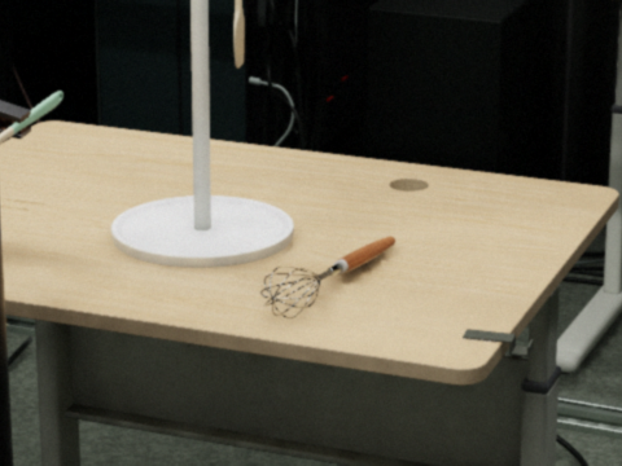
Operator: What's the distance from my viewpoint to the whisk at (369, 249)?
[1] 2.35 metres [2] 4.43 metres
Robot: 1
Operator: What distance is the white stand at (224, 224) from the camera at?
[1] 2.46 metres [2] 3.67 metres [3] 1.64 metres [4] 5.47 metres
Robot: 1
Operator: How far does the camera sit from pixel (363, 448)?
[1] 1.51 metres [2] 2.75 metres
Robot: 2
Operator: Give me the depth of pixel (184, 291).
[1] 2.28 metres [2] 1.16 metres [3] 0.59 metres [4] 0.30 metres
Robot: 1
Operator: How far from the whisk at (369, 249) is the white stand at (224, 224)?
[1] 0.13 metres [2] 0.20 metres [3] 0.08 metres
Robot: 2
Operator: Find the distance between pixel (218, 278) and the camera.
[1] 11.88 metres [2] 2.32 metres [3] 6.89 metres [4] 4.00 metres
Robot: 2
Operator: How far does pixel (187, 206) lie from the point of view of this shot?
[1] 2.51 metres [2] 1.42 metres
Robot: 1
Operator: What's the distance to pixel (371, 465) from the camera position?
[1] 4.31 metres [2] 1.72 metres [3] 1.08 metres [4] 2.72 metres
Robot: 4
